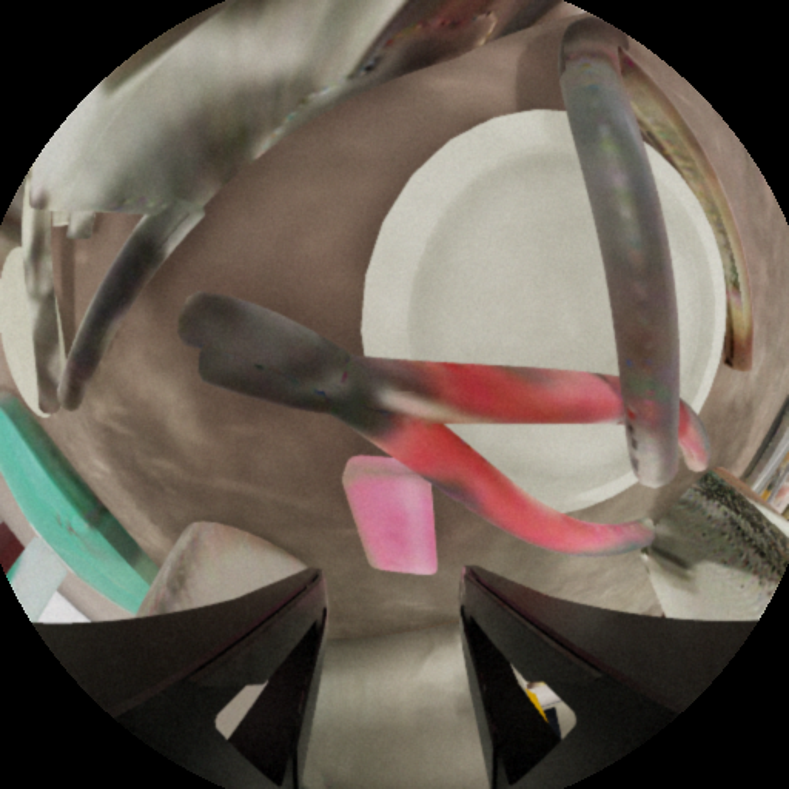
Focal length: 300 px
Up or down, in the image from the gripper's camera, to point the fingers at the spot at (x=341, y=681)? Use a full sentence.
Aiming the end effector at the spot at (x=341, y=681) requires, in the camera image, a move down.

Up or down, in the image from the gripper's camera, to point the fingers at the spot at (x=708, y=473)? Use a full sentence.
Aiming the end effector at the spot at (x=708, y=473) requires, in the camera image, a move up.

left or right for the spot at (x=681, y=526)
Use a full sentence.
In the photo, the spot at (x=681, y=526) is found to the right of the gripper.

gripper pushed 8 cm where it points... still short of the spot at (x=341, y=681)? (Y/N)
N

How far must the arm move sideways so the gripper is aligned with the spot at (x=708, y=473)? Roughly is fine. Use a full sentence.
The lateral offset of the spot at (x=708, y=473) from the gripper fingertips is 16 cm to the right.

To get my fingers lined up with the spot at (x=341, y=681), which way and how far do I move sideways? Roughly is fine. Use a full sentence.
Relative to the jaws, the side-to-side position of the spot at (x=341, y=681) is 3 cm to the left.

What depth would a depth sensor at the camera report for the spot at (x=708, y=473)? Roughly is fine. Use a full sentence.
From the viewpoint of this photo, the spot at (x=708, y=473) is 8 cm away.

